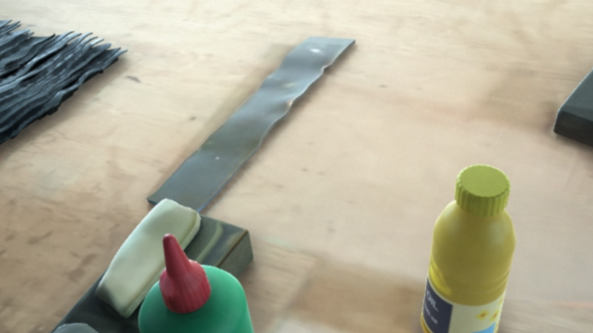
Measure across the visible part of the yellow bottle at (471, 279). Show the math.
Real span ≈ 4.2 cm
Edges: (428, 272), (506, 286)
Span in the image = √((506 − 428)² + (286 − 272)²) = 79 px
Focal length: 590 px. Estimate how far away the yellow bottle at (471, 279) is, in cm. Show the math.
Depth = focal length × real span / span in the image = 590 × 4.2 / 79 = 31.4 cm
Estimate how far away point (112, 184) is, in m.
0.47
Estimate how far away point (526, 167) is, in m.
0.47
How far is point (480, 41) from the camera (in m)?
0.61
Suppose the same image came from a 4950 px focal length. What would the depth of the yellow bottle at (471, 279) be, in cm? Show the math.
Depth = focal length × real span / span in the image = 4950 × 4.2 / 79 = 263.2 cm
